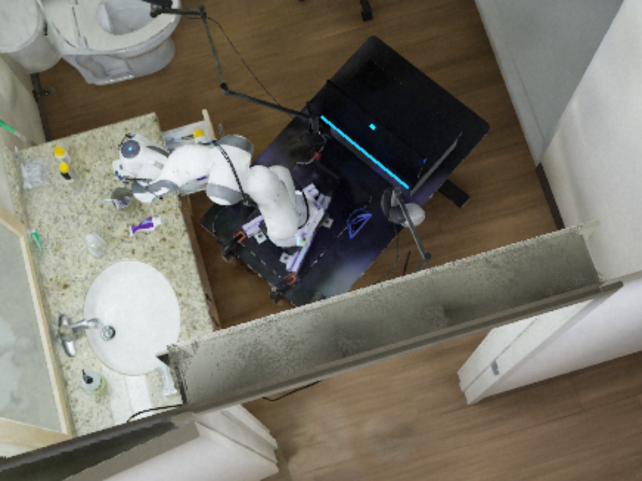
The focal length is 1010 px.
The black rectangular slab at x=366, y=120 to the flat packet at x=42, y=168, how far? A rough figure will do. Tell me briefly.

It comes to 1.2 m.

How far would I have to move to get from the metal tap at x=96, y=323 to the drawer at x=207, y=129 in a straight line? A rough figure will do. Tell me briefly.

I get 0.9 m.

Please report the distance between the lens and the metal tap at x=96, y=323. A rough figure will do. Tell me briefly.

3.5 m, roughly.

